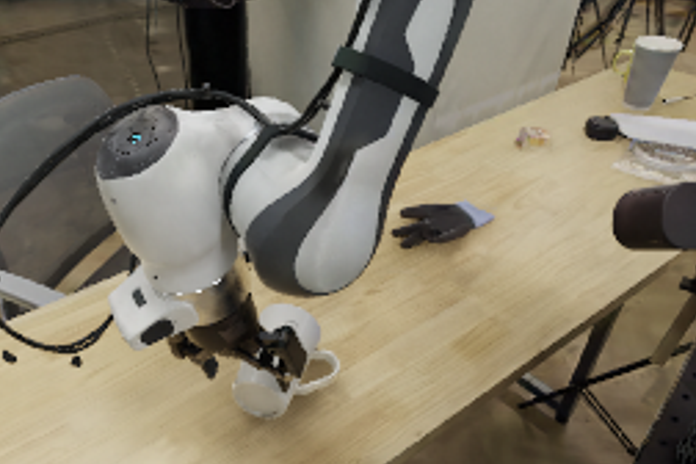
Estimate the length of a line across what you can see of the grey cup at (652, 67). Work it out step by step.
Physical size ≈ 15.7 cm
Opposite edges: (643, 109), (660, 36)
Size in the image = √((660 − 643)² + (109 − 36)²) = 75 px
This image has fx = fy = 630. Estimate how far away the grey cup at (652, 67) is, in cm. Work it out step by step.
Depth = focal length × physical size / size in the image = 630 × 15.7 / 75 = 131.9 cm
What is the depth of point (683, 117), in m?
1.391
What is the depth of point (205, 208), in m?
0.481
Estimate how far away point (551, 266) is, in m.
0.991
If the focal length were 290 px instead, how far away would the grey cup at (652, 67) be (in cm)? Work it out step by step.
Depth = focal length × physical size / size in the image = 290 × 15.7 / 75 = 60.7 cm
